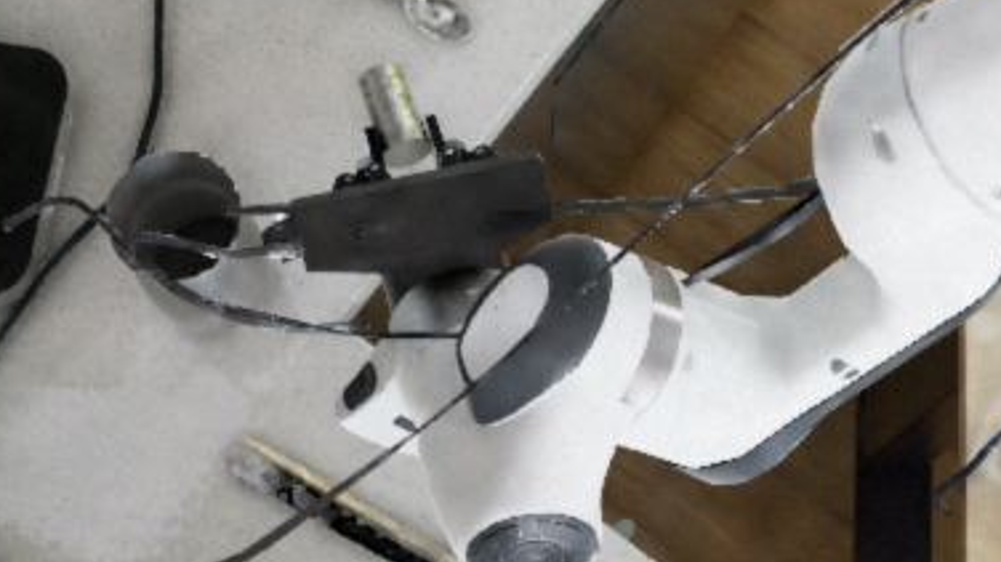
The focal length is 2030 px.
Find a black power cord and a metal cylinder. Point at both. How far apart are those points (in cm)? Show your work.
Black power cord: pixel (139, 153), depth ~ 136.3 cm
Metal cylinder: pixel (400, 139), depth ~ 127.5 cm
Offset in the image plane ~ 17.5 cm
Depth offset = 136.3 - 127.5 = 8.8 cm
Distance = sqrt(offset in the image plane**2 + depth offset**2) = sqrt(17.5**2 + 8.8**2) = 19.6 cm
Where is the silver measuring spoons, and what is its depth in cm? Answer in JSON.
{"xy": [427, 9], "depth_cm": 139.2}
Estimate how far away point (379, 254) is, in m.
1.111
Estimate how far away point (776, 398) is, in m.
1.037
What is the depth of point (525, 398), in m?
1.013
